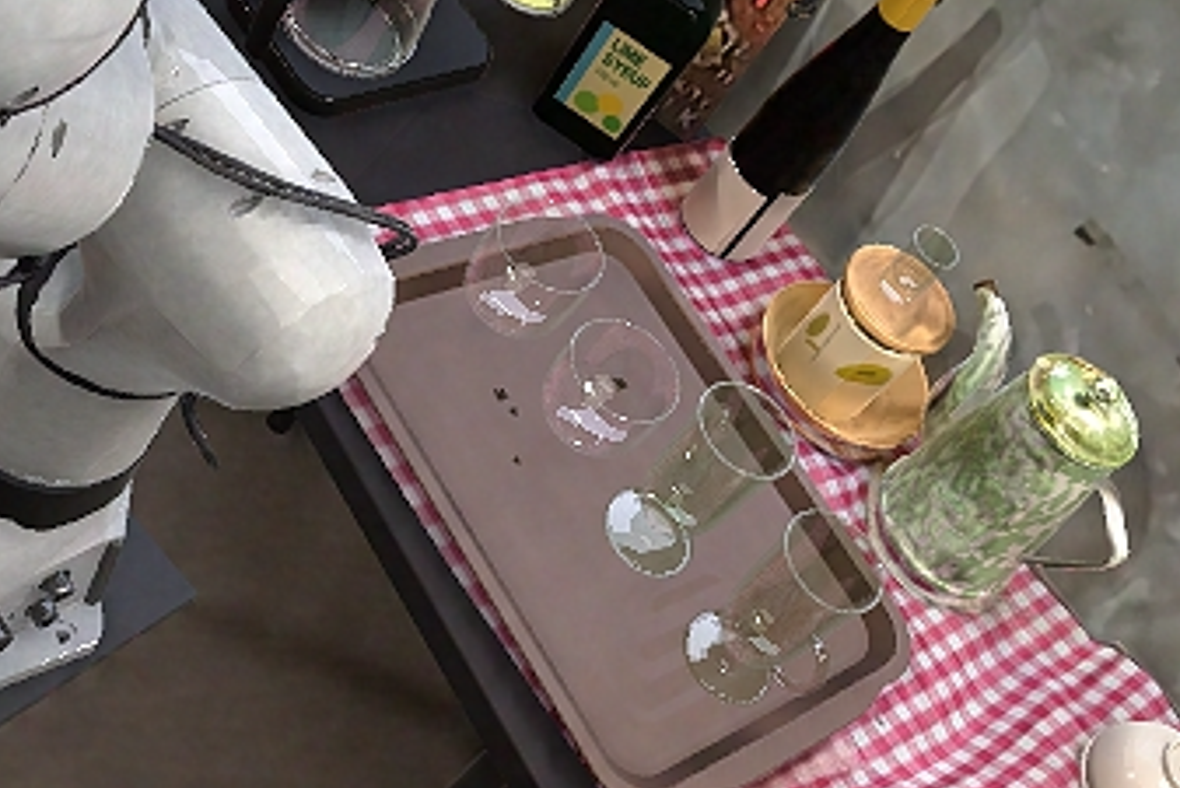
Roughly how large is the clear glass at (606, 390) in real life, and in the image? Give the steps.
True size: about 10.1 cm
Edges: (560, 437), (658, 339)
Apparent size = sqrt((658 - 560)^2 + (437 - 339)^2) = 139 px
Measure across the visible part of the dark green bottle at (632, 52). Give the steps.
True size: about 8.3 cm
Edges: (585, 21), (675, 81)
Apparent size = sqrt((675 - 585)^2 + (81 - 21)^2) = 108 px
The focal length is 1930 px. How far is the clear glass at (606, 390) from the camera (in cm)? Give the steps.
Depth = focal length * true size / apparent size = 1930 * 10.1 / 139 = 140.2 cm
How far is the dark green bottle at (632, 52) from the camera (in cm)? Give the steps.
Depth = focal length * true size / apparent size = 1930 * 8.3 / 108 = 148.3 cm
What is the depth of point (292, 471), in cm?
211.3
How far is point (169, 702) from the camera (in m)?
1.879
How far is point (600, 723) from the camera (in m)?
1.231
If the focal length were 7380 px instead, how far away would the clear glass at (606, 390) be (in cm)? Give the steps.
Depth = focal length * true size / apparent size = 7380 * 10.1 / 139 = 536.2 cm
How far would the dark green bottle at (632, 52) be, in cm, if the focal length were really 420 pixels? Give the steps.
Depth = focal length * true size / apparent size = 420 * 8.3 / 108 = 32.3 cm
